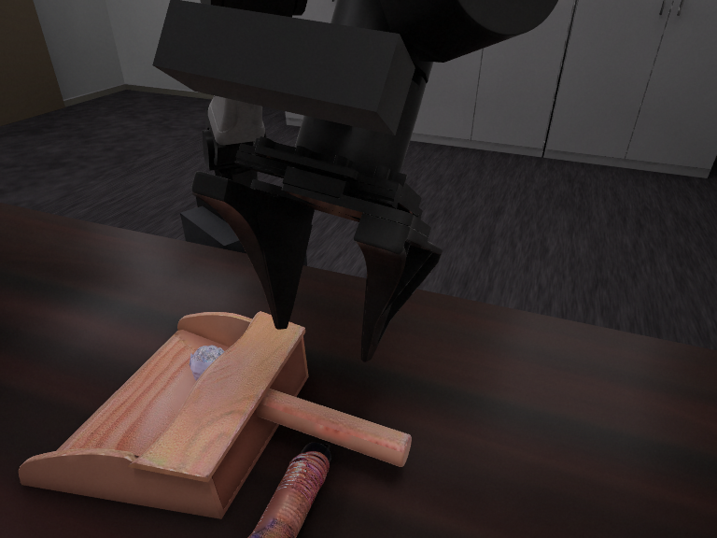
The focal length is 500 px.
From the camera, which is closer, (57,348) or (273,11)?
(273,11)

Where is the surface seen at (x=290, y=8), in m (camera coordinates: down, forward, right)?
(-0.245, 0.466, -0.064)

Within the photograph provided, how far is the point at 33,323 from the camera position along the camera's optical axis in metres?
0.547

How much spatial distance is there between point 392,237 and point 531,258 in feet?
6.577

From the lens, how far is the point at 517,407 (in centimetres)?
45.1

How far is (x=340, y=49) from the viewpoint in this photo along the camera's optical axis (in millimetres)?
160

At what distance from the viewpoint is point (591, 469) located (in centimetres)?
39.8

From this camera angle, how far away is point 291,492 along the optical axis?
13.70 inches

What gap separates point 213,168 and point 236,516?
1.591ft

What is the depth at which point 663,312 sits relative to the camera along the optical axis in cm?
176.6

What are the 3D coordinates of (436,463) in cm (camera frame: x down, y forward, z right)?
(15.7, 40.1, 6.3)

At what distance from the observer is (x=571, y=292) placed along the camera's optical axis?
1864 millimetres

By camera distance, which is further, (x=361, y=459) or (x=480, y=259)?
(x=480, y=259)

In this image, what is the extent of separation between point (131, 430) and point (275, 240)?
25.3cm

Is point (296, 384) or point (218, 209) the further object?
point (296, 384)

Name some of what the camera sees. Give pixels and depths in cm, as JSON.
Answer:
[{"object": "broom", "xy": [278, 520], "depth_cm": 33.1}, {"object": "wooden dustpan", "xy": [173, 452], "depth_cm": 33.4}]

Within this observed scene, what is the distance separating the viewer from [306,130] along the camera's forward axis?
9.60 inches

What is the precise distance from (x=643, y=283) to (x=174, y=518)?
1.998 meters
